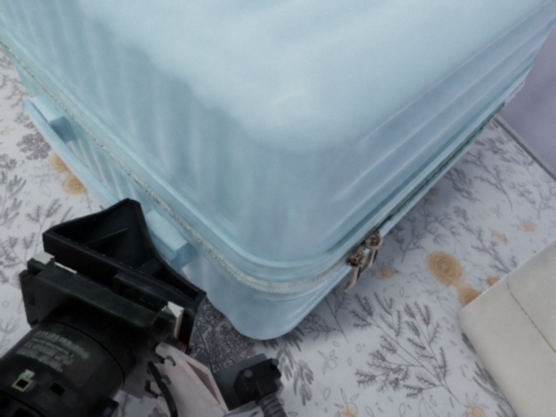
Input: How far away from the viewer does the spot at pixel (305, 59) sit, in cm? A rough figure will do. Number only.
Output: 14
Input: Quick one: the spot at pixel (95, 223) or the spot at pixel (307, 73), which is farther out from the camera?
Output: spot at pixel (95, 223)
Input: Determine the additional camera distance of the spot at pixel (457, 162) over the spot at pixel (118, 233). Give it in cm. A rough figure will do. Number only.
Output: 25
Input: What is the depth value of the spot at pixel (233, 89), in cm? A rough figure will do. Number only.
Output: 14
